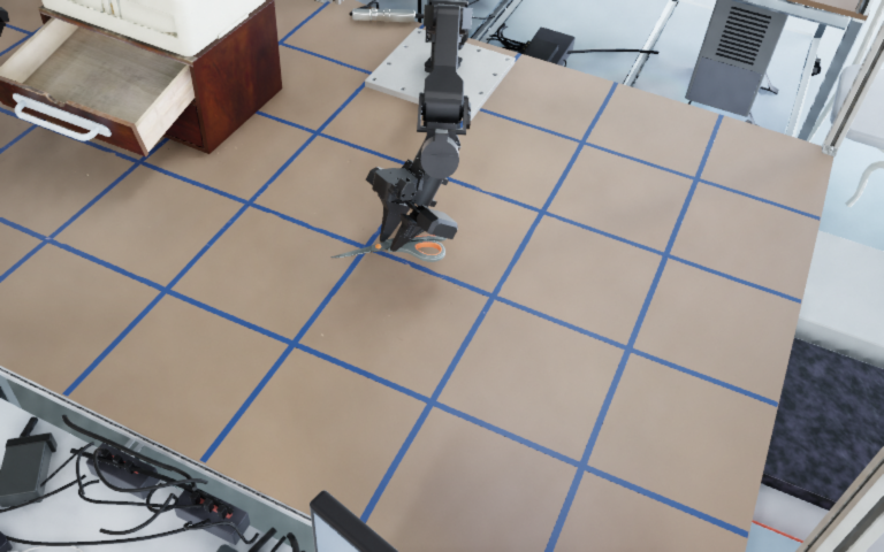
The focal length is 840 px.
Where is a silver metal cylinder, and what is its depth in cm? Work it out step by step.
Pixel: (396, 16)
Edges: (352, 14), (415, 16)
Size in the image = sqrt((415 - 352)^2 + (16 - 14)^2) = 63 px
Real size: about 14.7 cm
Depth = focal length * real size / size in the image = 840 * 14.7 / 63 = 196.0 cm
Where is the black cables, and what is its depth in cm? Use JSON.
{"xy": [162, 477], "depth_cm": 117.7}
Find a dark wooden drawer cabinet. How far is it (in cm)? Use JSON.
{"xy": [245, 81], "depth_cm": 163.5}
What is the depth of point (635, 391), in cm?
129.1
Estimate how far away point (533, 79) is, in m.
1.85
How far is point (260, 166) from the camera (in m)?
1.60
